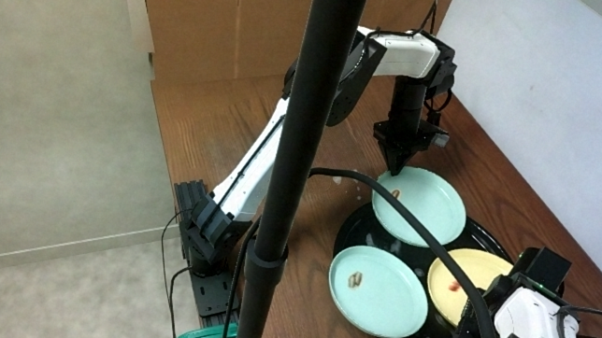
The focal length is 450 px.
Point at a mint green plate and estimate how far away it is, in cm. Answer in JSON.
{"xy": [395, 302], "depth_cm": 80.1}
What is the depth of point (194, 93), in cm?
113.6
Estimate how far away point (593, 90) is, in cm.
86.1
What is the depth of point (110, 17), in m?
1.001
